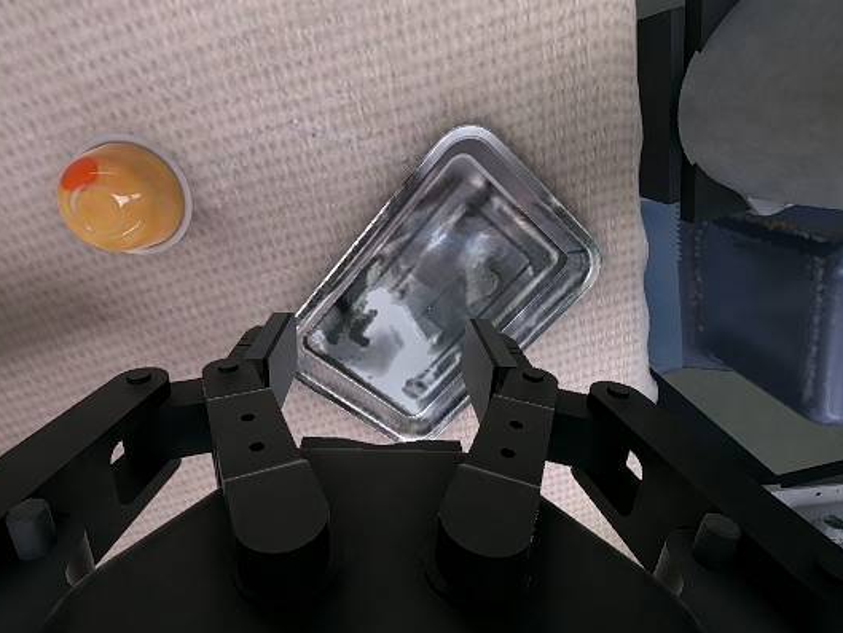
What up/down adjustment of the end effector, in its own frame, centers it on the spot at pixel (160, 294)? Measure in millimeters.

Down 55 millimeters

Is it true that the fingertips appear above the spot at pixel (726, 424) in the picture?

Yes

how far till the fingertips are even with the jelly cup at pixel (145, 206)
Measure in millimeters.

175 millimeters

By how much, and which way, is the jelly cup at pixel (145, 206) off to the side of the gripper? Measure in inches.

Left 6.2 inches

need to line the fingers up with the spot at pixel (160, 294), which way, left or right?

Left

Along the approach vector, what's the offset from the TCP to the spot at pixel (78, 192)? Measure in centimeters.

16.6 centimeters

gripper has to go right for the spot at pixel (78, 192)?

No

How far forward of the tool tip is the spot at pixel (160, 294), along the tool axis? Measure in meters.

0.219 meters

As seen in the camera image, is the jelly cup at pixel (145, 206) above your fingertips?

Yes

